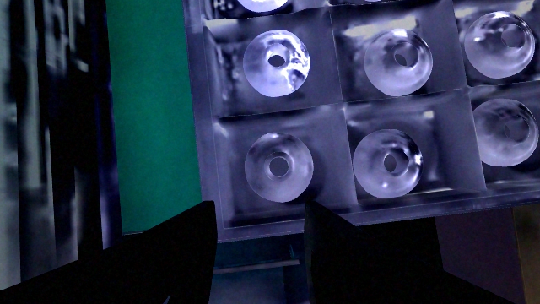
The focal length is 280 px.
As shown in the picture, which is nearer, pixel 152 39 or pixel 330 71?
pixel 330 71

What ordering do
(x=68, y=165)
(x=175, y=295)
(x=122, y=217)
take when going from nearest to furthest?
1. (x=175, y=295)
2. (x=68, y=165)
3. (x=122, y=217)

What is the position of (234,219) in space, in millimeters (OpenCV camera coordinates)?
(-18, 35, 147)

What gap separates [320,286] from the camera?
6.6 cm

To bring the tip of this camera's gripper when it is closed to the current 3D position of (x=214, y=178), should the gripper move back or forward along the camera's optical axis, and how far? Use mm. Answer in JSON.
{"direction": "forward", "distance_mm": 68}

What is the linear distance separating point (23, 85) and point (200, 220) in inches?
5.13

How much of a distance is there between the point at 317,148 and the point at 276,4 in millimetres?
86

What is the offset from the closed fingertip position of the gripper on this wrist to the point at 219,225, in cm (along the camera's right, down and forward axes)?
(-2.4, 1.9, 6.6)

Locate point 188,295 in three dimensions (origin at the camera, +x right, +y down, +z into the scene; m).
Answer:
(-0.019, 0.033, 0.065)

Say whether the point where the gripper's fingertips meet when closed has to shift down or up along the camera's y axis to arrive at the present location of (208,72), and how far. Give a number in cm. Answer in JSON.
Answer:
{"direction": "up", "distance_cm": 6.2}

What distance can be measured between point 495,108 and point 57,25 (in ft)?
0.802

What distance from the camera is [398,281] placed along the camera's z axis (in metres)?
0.033

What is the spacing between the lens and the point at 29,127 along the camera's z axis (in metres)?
0.133

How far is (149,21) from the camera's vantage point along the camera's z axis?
0.195 metres

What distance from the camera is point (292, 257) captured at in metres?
0.225

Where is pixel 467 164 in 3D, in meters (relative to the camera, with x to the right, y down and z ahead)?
(0.106, 0.007, 0.151)

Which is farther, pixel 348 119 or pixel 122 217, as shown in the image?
pixel 122 217

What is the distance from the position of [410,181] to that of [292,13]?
0.111 meters

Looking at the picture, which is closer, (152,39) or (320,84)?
(320,84)

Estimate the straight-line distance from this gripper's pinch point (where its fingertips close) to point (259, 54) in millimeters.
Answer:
104

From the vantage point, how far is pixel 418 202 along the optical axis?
14.4 cm

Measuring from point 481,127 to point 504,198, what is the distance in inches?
1.57

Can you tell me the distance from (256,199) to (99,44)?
0.148 meters

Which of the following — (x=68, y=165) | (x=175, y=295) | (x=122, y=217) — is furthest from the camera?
(x=122, y=217)

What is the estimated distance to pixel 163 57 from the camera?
19.2 cm

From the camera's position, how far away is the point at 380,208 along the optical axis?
143mm

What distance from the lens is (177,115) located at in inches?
7.43
